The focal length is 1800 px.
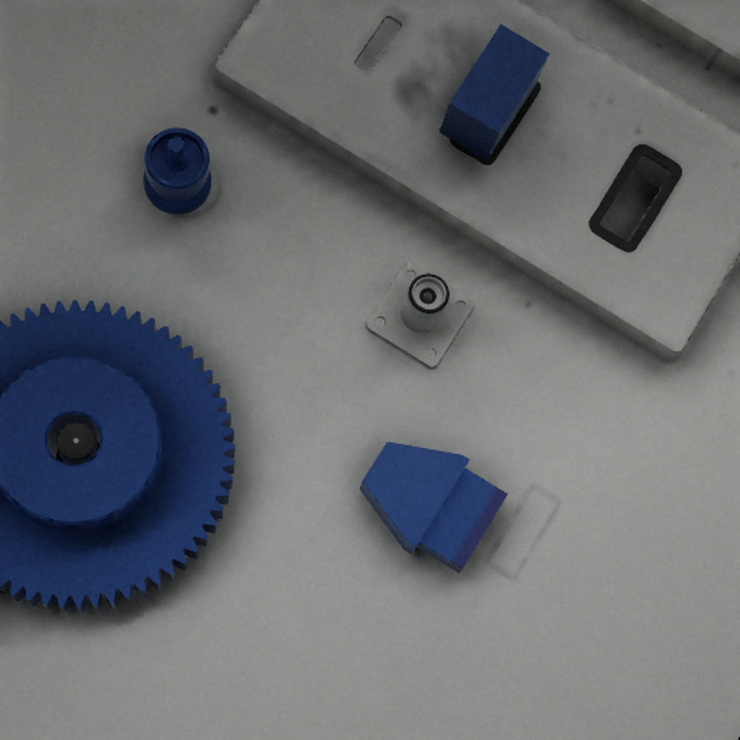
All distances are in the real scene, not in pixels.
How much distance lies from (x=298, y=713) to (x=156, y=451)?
2.37 inches

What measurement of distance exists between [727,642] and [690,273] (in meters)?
0.077

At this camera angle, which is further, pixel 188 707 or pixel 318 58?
pixel 318 58

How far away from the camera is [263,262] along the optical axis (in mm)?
382

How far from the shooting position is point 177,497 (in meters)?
0.358

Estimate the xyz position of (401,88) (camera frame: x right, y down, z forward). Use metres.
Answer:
(0.007, -0.060, 0.385)

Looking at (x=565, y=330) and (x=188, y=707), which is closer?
(x=188, y=707)

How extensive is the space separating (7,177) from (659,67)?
14.5 centimetres

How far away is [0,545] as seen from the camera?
352mm

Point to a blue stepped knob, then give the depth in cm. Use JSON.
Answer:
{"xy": [168, 171], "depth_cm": 37.1}

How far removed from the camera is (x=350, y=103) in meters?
0.383

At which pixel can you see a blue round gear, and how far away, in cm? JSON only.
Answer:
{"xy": [61, 372], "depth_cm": 35.1}

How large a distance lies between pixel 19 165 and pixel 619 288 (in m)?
0.130

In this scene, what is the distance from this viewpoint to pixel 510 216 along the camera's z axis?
380 mm

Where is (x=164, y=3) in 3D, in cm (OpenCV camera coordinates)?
(-4.5, -8.0, 39.4)

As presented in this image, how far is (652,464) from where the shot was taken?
0.378 meters

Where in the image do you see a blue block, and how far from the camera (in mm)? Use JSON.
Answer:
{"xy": [451, 521], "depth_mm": 363}

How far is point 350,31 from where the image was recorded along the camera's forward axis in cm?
38.7

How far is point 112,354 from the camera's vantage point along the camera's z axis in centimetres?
36.4
